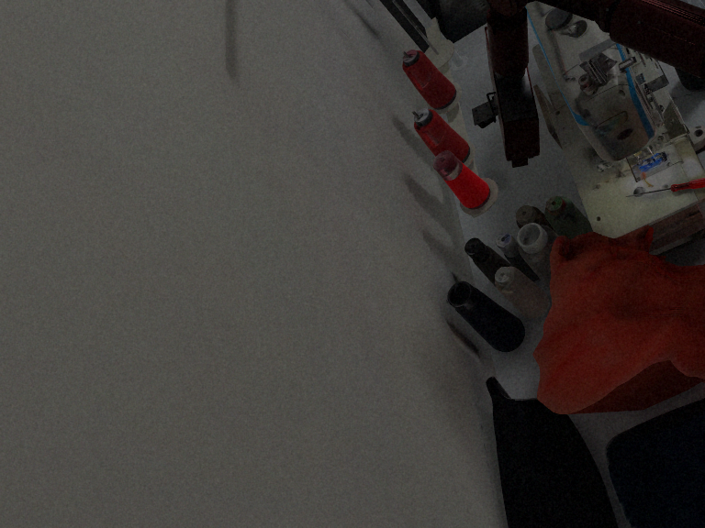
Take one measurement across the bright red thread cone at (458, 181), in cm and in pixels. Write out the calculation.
True span ≈ 4.4 cm
Endpoints: (451, 189), (470, 170)
Span in the image = sqrt((470 - 451)^2 + (189 - 170)^2) = 27 px
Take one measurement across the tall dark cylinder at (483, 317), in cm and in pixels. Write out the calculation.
True span ≈ 5.4 cm
Endpoints: (473, 328), (497, 304)
Span in the image = sqrt((497 - 473)^2 + (328 - 304)^2) = 34 px
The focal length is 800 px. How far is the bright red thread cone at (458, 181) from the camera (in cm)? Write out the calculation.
Depth = focal length * true span / span in the image = 800 * 4.4 / 27 = 130.4 cm
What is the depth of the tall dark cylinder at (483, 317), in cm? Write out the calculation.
Depth = focal length * true span / span in the image = 800 * 5.4 / 34 = 127.1 cm
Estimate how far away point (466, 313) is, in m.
1.238
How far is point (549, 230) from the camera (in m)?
1.214
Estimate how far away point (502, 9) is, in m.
0.900
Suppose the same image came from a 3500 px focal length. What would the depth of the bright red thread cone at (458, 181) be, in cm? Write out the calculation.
Depth = focal length * true span / span in the image = 3500 * 4.4 / 27 = 570.4 cm
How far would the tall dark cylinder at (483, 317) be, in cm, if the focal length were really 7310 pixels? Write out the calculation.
Depth = focal length * true span / span in the image = 7310 * 5.4 / 34 = 1161.0 cm
